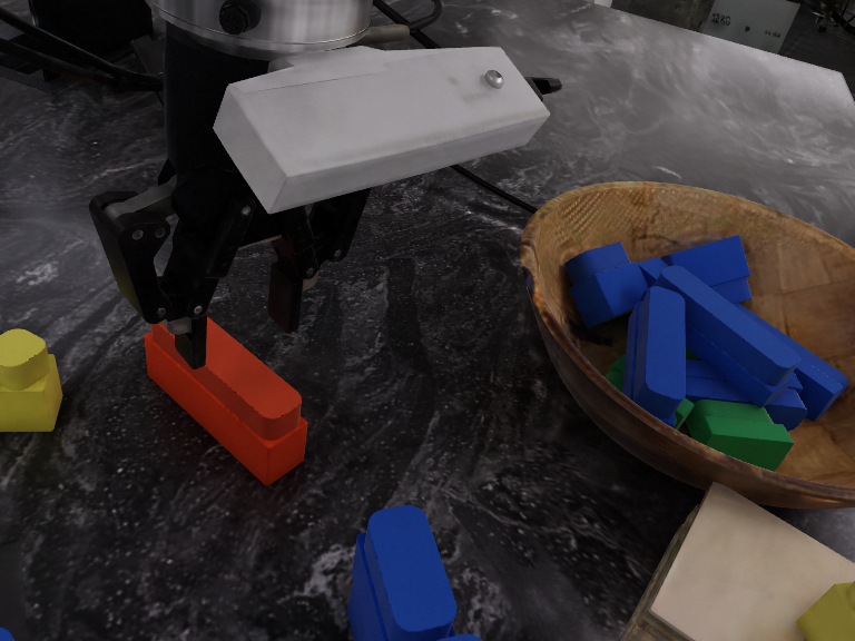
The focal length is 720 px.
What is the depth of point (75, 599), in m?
0.380
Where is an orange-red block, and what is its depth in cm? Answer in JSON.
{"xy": [239, 417], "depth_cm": 44.1}
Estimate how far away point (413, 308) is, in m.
0.613
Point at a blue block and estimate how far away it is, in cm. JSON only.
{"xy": [389, 602], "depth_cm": 30.9}
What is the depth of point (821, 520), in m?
0.516
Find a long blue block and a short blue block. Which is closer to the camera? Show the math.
Long blue block: at (645, 356), depth: about 50.1 cm
Short blue block: at (595, 287), depth: about 59.8 cm
Depths: 50.1 < 59.8
Closer: long blue block
